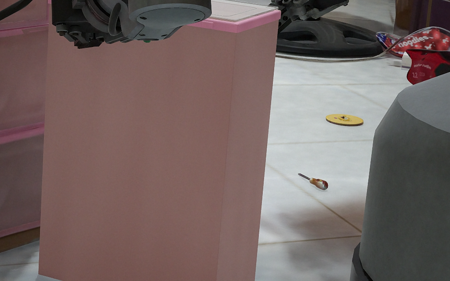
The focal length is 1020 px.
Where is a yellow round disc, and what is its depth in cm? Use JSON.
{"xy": [330, 119], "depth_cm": 181.2}
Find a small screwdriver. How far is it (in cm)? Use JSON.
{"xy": [320, 183], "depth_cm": 143.3}
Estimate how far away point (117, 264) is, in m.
1.04
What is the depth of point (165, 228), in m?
1.01
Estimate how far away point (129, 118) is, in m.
1.00
